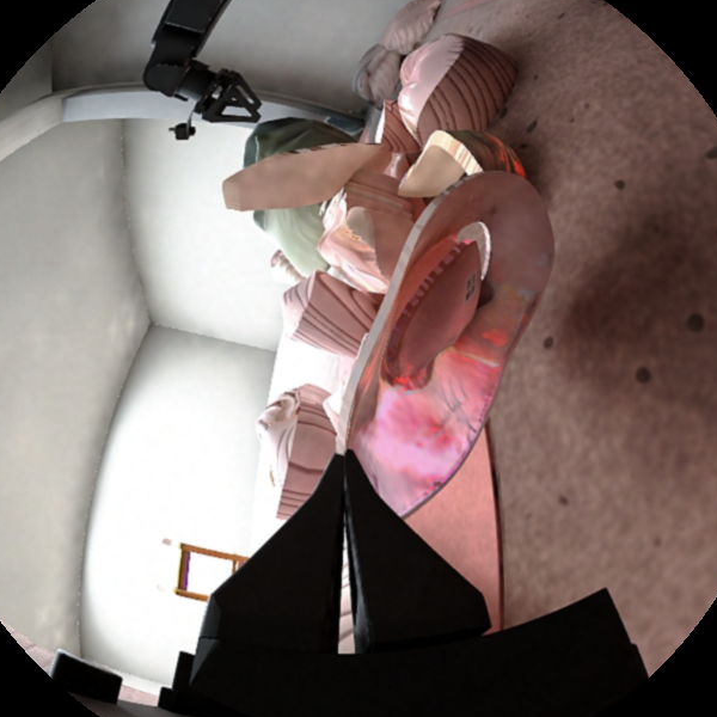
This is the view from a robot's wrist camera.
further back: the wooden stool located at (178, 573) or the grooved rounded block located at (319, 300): wooden stool
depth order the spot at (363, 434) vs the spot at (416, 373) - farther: spot at (416, 373)
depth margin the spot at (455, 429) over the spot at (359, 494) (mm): 102
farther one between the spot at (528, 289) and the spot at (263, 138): spot at (263, 138)
